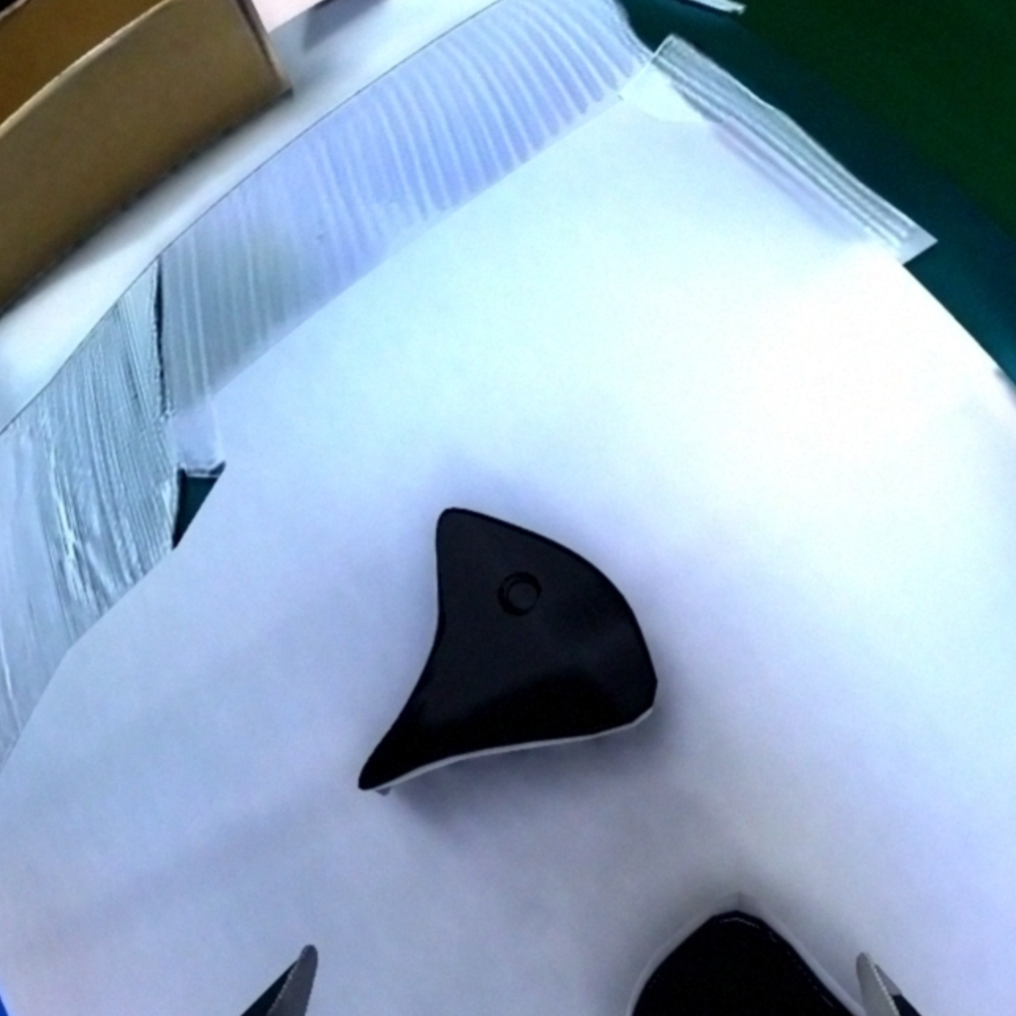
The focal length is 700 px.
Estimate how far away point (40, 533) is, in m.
0.197
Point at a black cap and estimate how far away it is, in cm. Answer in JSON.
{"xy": [542, 624], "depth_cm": 14.1}
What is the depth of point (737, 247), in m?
0.208
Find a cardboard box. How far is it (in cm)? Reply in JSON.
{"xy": [112, 90], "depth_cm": 21.0}
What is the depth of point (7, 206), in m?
0.210
